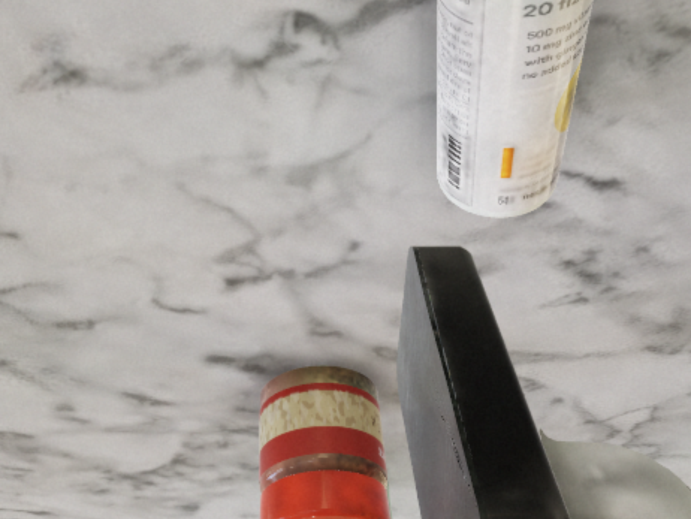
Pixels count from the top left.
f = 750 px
How far into the scene is the red capped small jar located at 343,425, counting from the camera? A rough figure will do.

0.26 m

how far pixel 486,431 from the red capped small jar located at 343,425
A rough figure will do.

0.20 m

Estimate depth: pixel 277,96. A rough figure will do.

0.18 m

i need the depth for pixel 486,431
A rough figure will do.

0.06 m

Can you tell how far pixel 485,201 is from the camera? A rough figure will do.

0.17 m

Say which is nearer to the lens: pixel 425,383 or pixel 548,515.

pixel 548,515

